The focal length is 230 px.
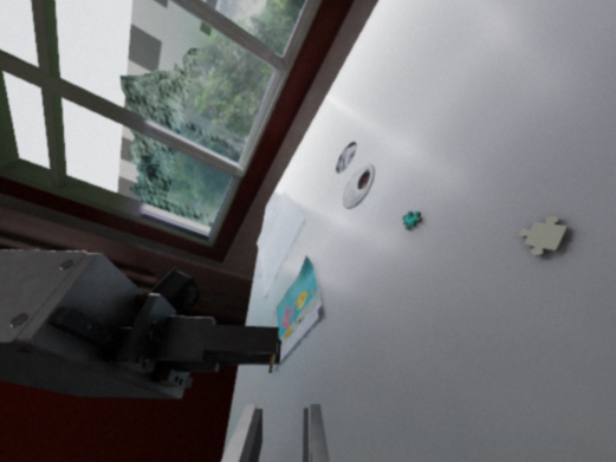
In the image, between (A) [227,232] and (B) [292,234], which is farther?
(A) [227,232]

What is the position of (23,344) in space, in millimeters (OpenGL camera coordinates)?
(-109, -43, -85)

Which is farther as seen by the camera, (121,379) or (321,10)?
(321,10)

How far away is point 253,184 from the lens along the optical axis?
1.595m

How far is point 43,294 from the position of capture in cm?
9.7

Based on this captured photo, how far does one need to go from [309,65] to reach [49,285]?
1.408m

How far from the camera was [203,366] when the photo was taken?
156 mm

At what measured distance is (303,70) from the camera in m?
1.204

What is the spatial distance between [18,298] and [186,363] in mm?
96

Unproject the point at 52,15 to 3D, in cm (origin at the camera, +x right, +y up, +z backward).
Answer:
(-119.7, 100.0, -105.5)

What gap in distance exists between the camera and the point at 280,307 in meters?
0.401

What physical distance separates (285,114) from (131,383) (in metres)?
1.415

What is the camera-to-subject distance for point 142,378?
5.74 inches

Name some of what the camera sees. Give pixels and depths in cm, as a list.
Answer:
- plain white paper sheet (273, 248): 59.2 cm
- printed cartoon picture sheet (294, 325): 33.1 cm
- round disc (357, 193): 31.1 cm

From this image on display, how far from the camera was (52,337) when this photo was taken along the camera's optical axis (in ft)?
0.303

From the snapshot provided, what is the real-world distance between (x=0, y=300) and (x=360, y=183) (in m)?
0.331

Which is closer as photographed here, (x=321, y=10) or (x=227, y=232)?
(x=321, y=10)

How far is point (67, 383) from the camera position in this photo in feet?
0.470
